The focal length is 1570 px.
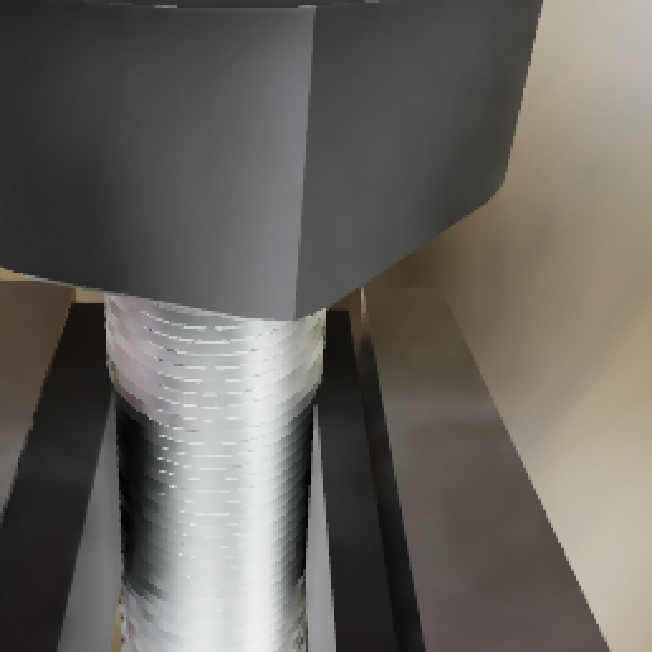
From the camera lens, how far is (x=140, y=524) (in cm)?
7.4

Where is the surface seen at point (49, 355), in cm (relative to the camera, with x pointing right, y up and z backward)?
(-1.3, -0.1, -7.2)

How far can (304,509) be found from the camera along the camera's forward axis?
0.076m

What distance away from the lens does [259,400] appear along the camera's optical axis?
0.068m

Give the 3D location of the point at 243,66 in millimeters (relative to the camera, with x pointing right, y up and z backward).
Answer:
(-3, 8, -48)

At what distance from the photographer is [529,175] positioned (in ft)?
0.806

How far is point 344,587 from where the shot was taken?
0.056 meters

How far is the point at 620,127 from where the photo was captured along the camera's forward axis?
240 mm

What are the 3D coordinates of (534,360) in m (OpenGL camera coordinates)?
(0.036, -0.006, -0.273)

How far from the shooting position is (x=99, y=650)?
0.221ft

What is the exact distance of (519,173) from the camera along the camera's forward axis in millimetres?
245

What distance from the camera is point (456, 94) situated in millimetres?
55

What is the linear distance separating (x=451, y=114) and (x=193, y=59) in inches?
0.44
